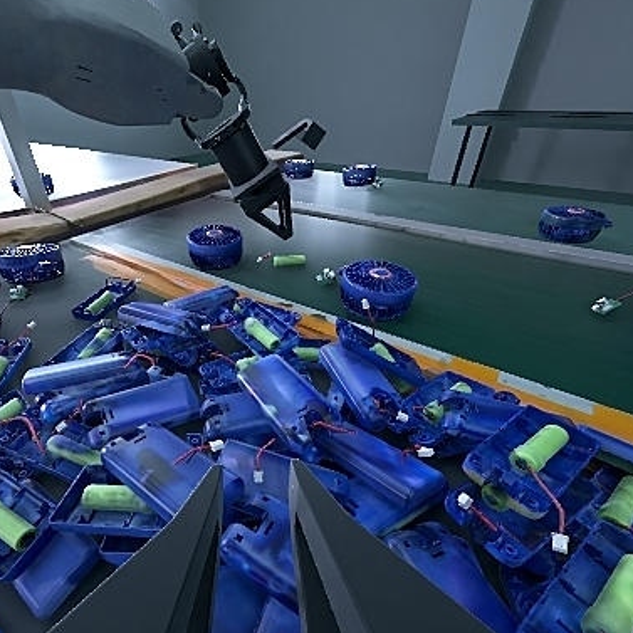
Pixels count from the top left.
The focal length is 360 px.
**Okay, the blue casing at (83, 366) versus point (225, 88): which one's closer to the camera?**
blue casing at (83, 366)

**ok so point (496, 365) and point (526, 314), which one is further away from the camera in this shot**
point (526, 314)

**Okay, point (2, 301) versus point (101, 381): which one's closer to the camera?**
point (101, 381)

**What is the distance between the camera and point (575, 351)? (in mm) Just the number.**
429

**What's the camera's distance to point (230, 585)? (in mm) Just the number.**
163

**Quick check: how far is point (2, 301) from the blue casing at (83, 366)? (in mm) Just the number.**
308

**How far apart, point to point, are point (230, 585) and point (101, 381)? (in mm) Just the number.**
197

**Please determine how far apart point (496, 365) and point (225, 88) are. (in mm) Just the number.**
420

